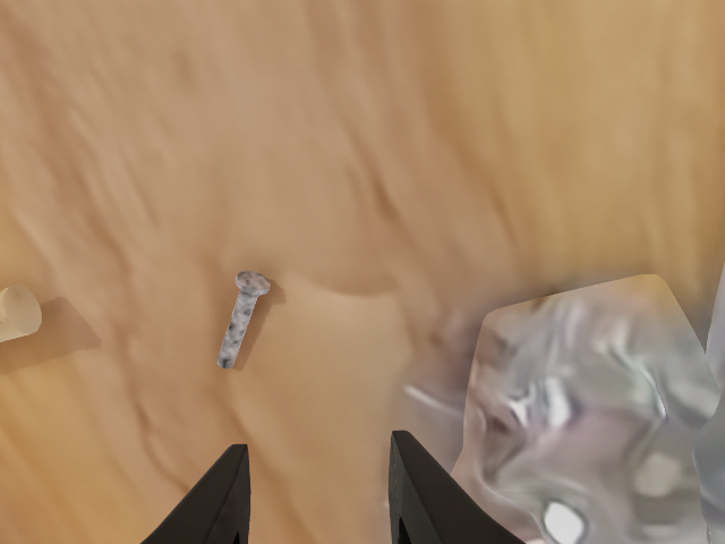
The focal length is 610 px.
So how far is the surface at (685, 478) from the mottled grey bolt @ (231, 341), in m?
About 0.114 meters.

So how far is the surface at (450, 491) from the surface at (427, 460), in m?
About 0.011 meters.

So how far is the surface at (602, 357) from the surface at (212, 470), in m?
About 0.097 meters.

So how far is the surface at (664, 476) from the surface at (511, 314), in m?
About 0.051 meters.

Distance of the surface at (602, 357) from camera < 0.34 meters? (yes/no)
Yes.

